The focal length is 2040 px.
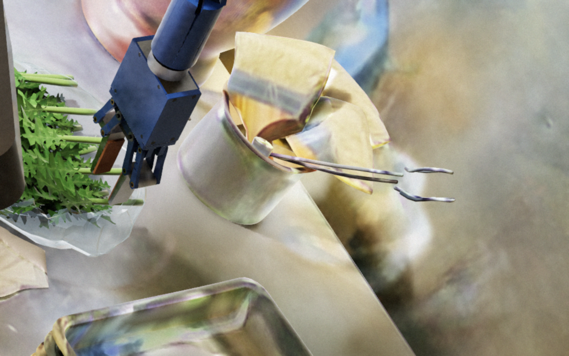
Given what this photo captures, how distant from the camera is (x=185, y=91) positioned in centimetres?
200.9

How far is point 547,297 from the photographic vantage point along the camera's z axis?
2.346m

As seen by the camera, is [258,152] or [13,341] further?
[258,152]

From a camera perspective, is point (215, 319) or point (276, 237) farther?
point (276, 237)

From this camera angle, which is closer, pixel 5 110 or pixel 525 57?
pixel 5 110

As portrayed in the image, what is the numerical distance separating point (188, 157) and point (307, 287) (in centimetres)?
20.3

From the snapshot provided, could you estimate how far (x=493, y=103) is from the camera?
238.4cm

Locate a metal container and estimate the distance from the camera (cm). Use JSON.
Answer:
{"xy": [204, 167], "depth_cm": 233.1}

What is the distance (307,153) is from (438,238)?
0.221 meters

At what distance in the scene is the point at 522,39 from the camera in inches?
92.68

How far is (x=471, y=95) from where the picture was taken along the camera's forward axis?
2.402m

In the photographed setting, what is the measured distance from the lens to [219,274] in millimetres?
2275

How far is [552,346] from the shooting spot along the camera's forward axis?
2.344 meters

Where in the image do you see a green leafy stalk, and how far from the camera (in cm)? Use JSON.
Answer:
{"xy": [35, 107], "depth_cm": 221.6}

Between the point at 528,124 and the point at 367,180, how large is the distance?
8.31 inches

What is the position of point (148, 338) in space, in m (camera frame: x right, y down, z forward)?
(-0.134, 0.158, 2.004)

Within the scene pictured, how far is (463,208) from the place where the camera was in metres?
2.416

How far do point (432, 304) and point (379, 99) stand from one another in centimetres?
25.8

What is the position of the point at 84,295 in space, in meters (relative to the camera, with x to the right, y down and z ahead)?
(-0.207, 0.121, 2.112)
